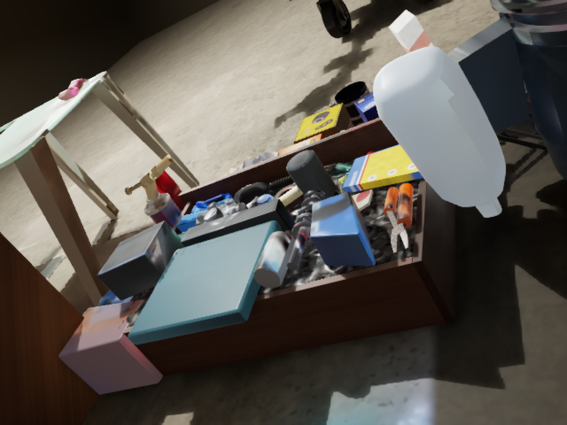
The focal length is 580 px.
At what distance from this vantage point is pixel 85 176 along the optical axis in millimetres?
1921

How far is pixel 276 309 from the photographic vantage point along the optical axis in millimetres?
928

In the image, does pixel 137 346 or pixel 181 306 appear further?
pixel 137 346

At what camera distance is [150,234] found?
1.160 metres

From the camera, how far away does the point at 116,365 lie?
110.3 centimetres

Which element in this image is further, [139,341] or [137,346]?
[137,346]

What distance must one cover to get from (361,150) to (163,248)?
0.449 meters

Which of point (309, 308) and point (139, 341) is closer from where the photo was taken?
point (309, 308)

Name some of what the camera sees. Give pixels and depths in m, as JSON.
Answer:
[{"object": "flat teal box", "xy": [218, 265], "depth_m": 1.022}, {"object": "blue box", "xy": [336, 244], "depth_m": 0.851}, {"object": "grey-white cylinder", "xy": [269, 272], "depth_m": 0.903}, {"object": "mint green furniture", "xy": [27, 141], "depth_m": 1.363}]

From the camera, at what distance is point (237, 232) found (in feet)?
3.544

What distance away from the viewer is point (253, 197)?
1.283 meters

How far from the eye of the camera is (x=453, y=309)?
2.836ft

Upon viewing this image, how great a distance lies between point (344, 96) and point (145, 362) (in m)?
0.902

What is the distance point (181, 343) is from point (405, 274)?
44.8 centimetres

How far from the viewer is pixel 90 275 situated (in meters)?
1.425

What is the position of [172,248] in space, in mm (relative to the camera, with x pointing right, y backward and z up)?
(-224, -1169, -72)

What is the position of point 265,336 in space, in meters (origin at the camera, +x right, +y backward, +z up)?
(-0.031, -0.978, -0.210)

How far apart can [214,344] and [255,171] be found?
0.429m
